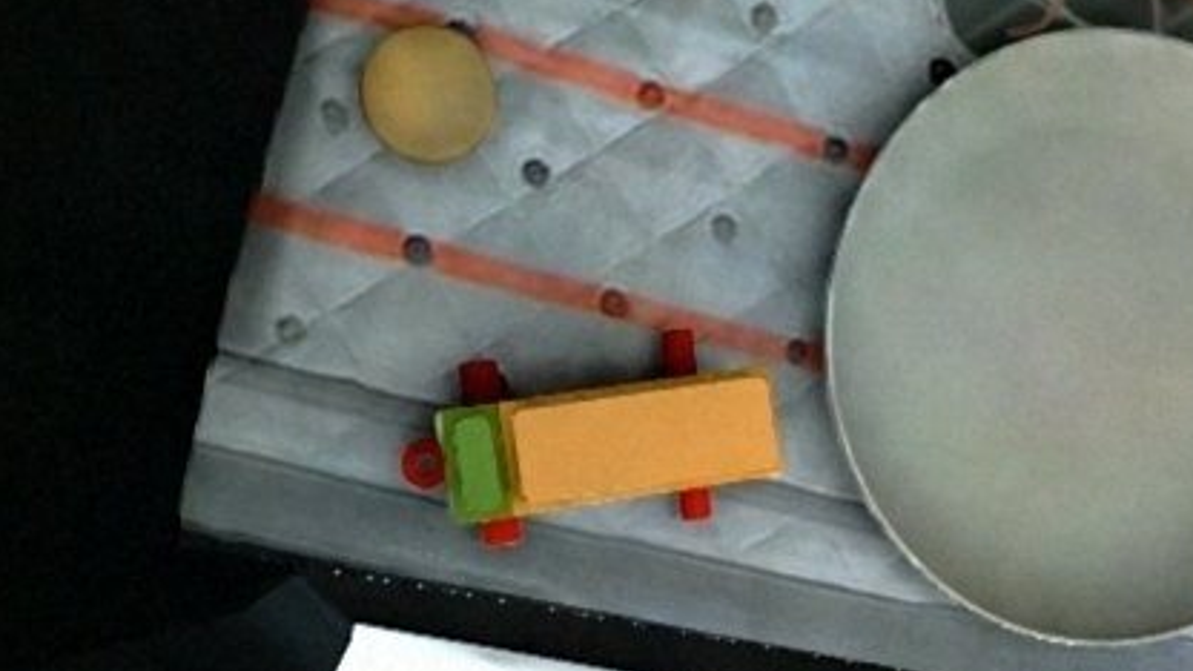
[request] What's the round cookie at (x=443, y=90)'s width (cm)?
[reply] 4.2
